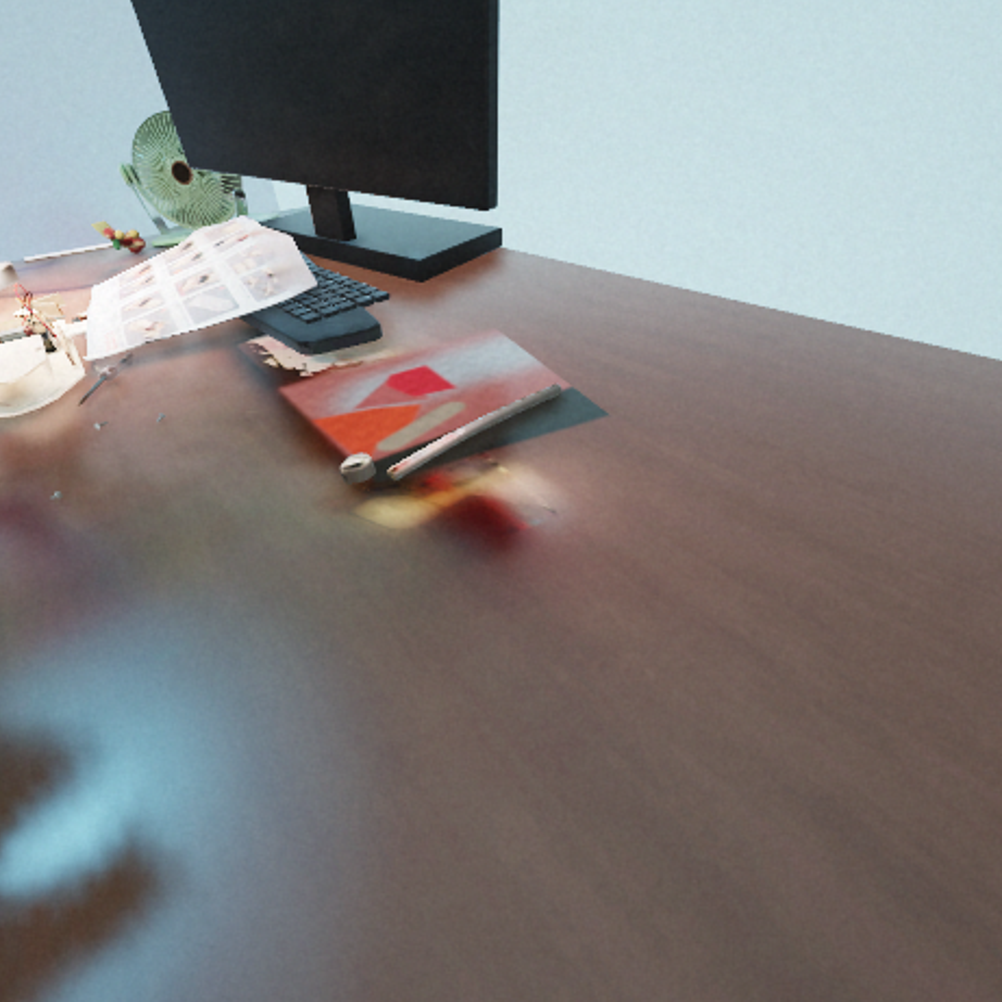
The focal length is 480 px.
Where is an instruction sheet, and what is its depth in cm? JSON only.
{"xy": [170, 285], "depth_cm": 51.6}
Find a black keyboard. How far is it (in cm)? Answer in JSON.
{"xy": [303, 316], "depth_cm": 44.0}
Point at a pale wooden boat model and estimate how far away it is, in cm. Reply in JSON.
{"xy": [14, 361], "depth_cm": 38.1}
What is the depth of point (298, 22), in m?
0.446
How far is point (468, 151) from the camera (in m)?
0.414
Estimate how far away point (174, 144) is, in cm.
72.9
